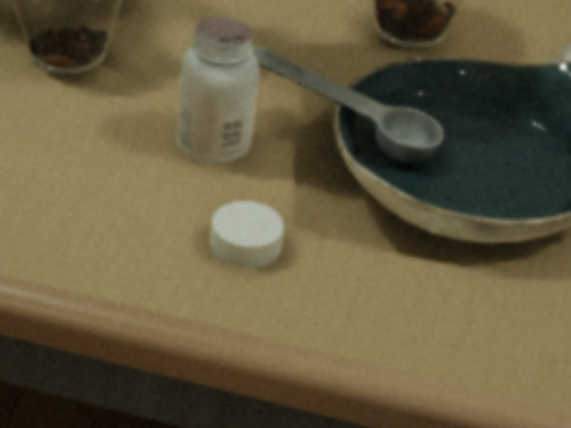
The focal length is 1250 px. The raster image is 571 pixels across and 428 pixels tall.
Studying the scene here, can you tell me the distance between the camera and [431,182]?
81.4 centimetres

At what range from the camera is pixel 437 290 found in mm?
752

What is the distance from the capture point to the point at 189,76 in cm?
79.2

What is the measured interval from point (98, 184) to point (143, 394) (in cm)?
13.8

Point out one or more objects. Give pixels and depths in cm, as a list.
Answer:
- white bottle cap (254, 243): 74.0 cm
- grey spoon (414, 143): 84.1 cm
- blue bowl (522, 126): 87.6 cm

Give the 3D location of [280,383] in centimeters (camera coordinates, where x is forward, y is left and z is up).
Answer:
(69.6, 0.3, -9.5)

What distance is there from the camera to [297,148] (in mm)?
850

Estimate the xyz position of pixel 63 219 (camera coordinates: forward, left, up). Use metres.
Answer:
(0.765, 0.137, -0.003)

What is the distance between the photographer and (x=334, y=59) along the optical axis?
3.095 ft

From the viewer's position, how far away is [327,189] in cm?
81.8

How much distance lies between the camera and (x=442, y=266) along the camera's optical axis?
2.525ft

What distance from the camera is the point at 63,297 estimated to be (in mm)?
711
